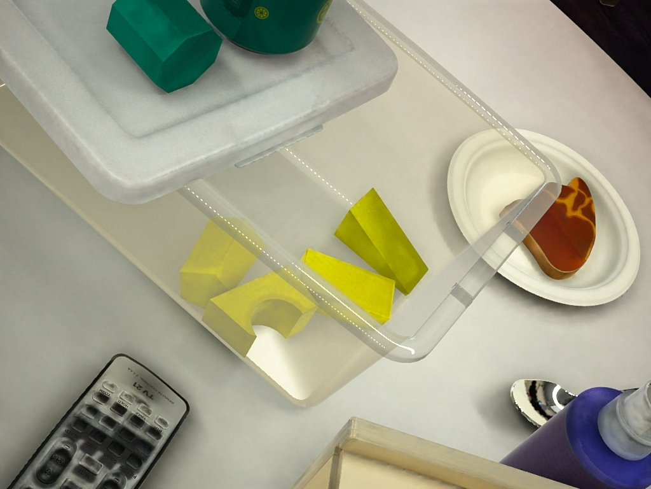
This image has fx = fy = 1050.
What's the range from the camera to the remote control located at 114,447, in centimeters? 50.8 cm.
Report the depth value at the long yellow block located at 380,235. Give it in centimeters. 65.7 cm.
How much distance separates the camera from the surface at 311,60, in centimeters? 56.0 cm.
